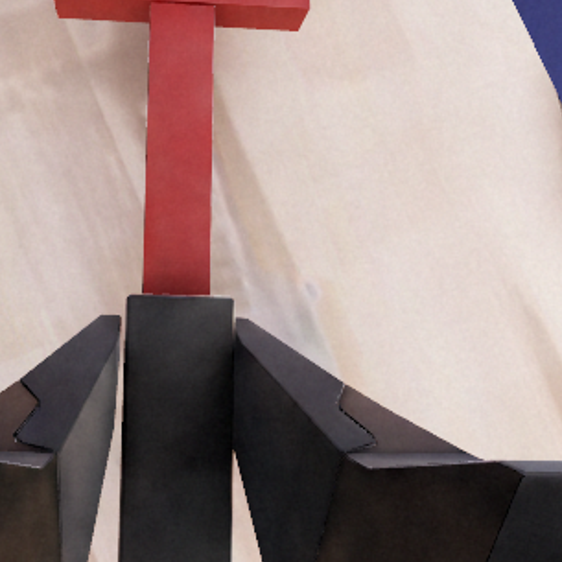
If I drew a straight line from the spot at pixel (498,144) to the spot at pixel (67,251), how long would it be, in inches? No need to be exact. 6in
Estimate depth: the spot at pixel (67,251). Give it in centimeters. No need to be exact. 17cm
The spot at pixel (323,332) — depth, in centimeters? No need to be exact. 19cm
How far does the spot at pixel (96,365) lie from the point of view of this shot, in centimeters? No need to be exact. 8cm
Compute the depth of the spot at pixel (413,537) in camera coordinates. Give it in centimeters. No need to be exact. 5cm
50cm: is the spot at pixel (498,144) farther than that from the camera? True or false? false
